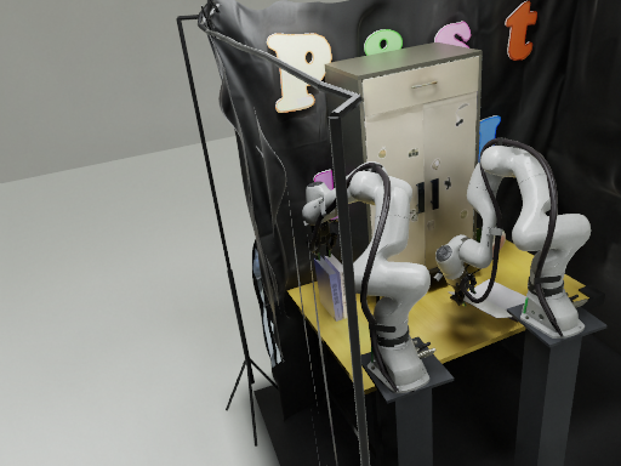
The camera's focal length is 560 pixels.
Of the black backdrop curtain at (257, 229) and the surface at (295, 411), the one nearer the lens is the black backdrop curtain at (257, 229).
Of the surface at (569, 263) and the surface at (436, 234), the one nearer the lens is the surface at (436, 234).
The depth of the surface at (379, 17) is 2.4 m.
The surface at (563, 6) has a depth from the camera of 2.7 m.
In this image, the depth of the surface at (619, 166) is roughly 2.7 m.
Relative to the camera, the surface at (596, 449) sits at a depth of 2.7 m.
